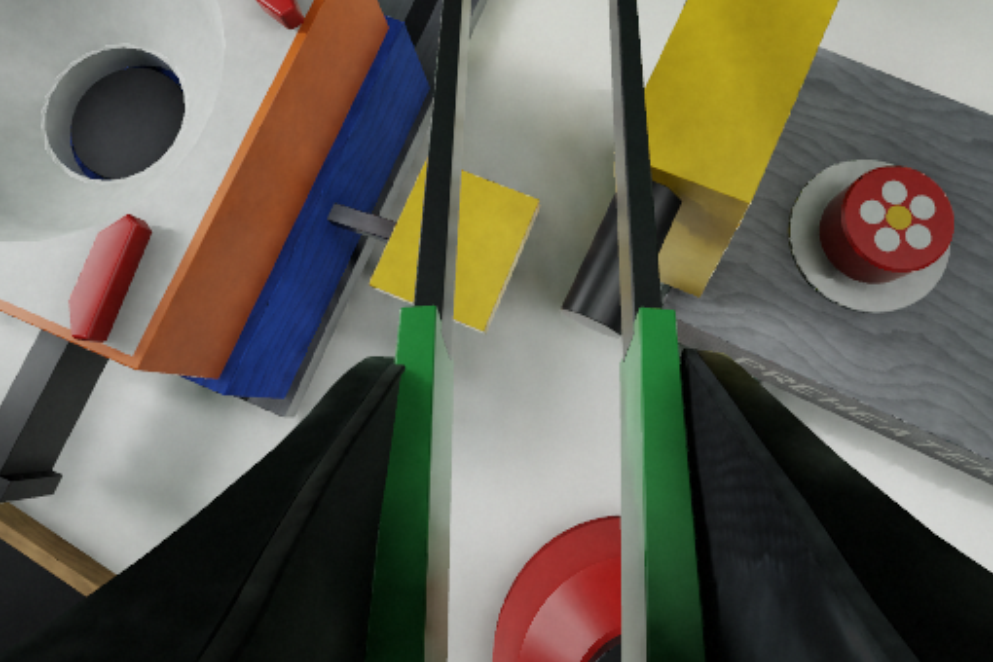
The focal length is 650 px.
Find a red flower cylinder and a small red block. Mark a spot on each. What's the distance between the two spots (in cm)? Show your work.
Red flower cylinder: at (871, 215), depth ≈ 21.0 cm
Small red block: at (102, 265), depth ≈ 16.9 cm
Difference across the image ≈ 22.2 cm
Depth difference = 21.0 − 16.9 = 4.1 cm
Total distance = √(difference across the image² + depth difference²) = √(22.2² + 4.1²) = 22.6 cm
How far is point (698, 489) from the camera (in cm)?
7.2
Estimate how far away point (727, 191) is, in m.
0.140
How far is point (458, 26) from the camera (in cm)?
10.6
